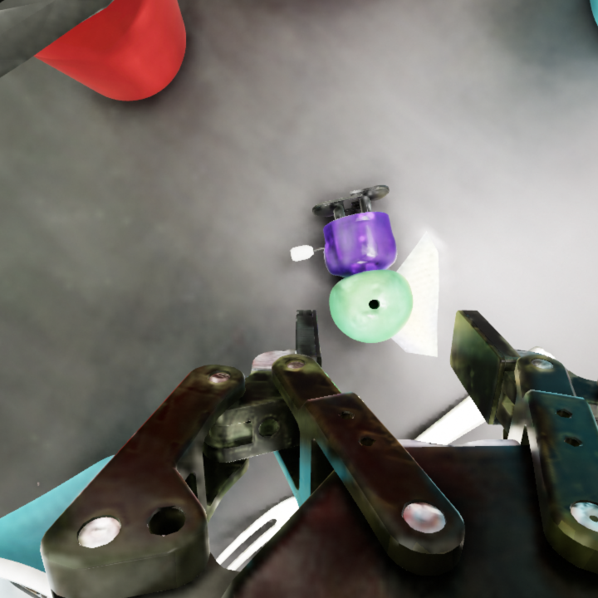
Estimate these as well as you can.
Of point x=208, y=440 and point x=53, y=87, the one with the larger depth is point x=53, y=87.
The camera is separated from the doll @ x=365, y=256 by 19.4 cm.
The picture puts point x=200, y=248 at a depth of 21.9 cm.
